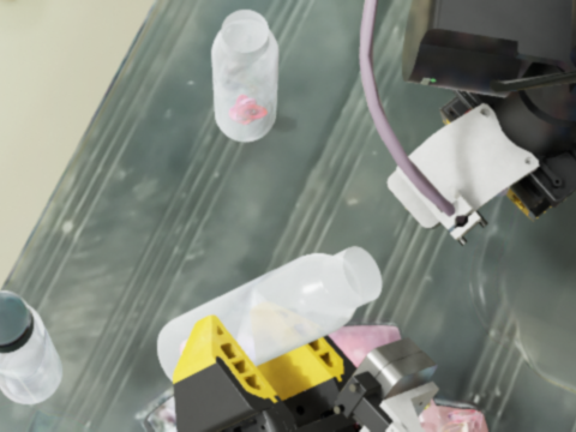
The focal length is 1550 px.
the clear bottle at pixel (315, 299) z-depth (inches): 33
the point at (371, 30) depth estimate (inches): 34
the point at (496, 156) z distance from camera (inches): 37
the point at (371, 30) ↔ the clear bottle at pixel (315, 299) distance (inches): 6
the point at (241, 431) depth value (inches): 33
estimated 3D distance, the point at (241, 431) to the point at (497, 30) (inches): 10
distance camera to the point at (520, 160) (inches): 37
